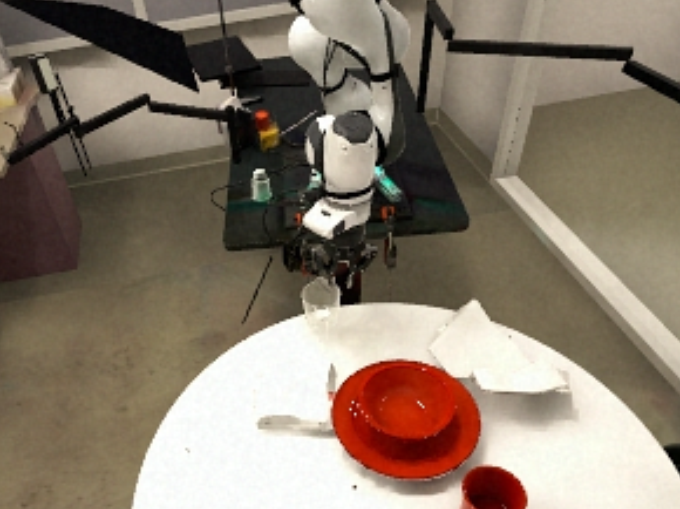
how wide the red bowl located at (420, 414) is? Use a full sentence.

The breadth of the red bowl located at (420, 414) is about 6.5 in.

How far from the camera would you say the red mug is? Use a full sentence.

The red mug has a depth from the camera of 36.1 in.

